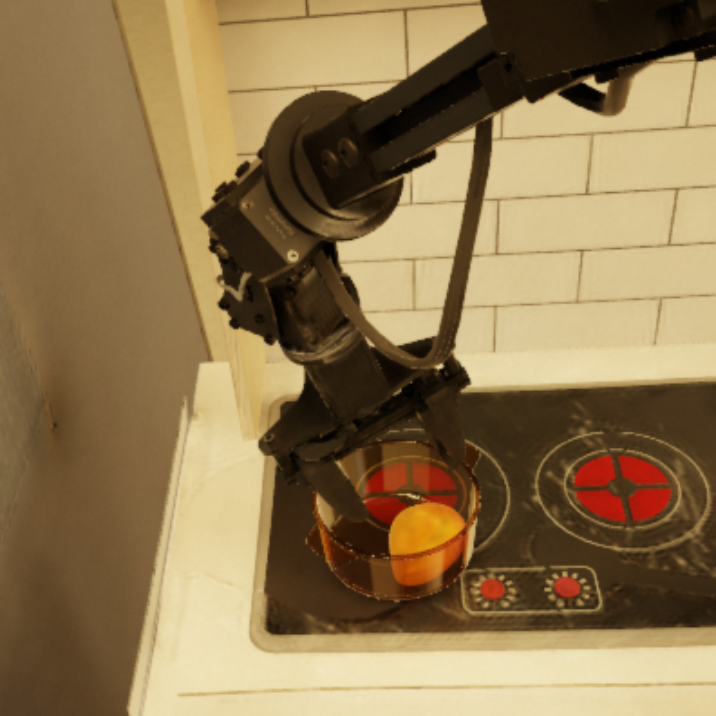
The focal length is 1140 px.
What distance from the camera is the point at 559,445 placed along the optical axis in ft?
2.152

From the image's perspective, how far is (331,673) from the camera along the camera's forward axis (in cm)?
54.4

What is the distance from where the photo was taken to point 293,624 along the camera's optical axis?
564mm

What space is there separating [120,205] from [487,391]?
1.905ft

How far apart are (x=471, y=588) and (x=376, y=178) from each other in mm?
286

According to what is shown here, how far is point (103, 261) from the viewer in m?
1.074

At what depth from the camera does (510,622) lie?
55.8 cm

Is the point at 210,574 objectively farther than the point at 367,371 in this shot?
Yes

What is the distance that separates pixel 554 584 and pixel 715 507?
0.103 metres

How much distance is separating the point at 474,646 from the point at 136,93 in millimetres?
888

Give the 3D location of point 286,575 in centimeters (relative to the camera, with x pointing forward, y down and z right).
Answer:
(59.0, 11.4, -3.7)

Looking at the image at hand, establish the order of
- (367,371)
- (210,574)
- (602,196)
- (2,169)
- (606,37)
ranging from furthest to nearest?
(2,169)
(602,196)
(210,574)
(367,371)
(606,37)

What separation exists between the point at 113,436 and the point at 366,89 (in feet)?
1.712

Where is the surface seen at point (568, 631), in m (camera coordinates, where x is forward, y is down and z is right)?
(0.552, 0.132, 0.102)

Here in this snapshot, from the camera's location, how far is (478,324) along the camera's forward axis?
0.720 meters

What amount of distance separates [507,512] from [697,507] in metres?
0.099

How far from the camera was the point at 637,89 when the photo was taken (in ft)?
2.053

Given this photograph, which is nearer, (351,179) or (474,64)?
(474,64)

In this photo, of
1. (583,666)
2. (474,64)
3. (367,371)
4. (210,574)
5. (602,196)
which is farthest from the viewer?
(602,196)

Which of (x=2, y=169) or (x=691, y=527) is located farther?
(x=2, y=169)

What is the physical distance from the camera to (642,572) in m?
0.580

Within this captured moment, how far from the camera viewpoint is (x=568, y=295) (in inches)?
27.83

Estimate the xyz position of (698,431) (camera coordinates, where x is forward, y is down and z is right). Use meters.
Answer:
(0.659, 0.042, 0.192)
